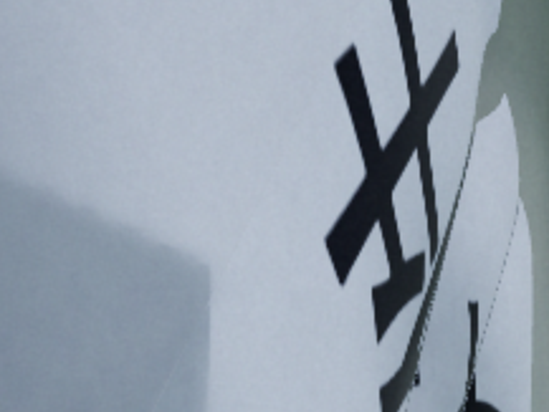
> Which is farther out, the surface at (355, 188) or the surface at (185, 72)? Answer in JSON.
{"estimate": "surface at (355, 188)"}
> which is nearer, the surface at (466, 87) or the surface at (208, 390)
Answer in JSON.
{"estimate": "surface at (208, 390)"}
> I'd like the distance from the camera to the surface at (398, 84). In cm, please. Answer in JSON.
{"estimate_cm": 15.0}
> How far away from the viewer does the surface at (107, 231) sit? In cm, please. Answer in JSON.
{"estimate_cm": 8.8}
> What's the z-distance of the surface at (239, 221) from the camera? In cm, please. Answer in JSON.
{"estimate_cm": 10.6}
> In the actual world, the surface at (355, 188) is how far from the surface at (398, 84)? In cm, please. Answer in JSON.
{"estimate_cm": 2.6}
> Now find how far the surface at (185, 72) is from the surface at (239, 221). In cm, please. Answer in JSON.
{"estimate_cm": 1.9}
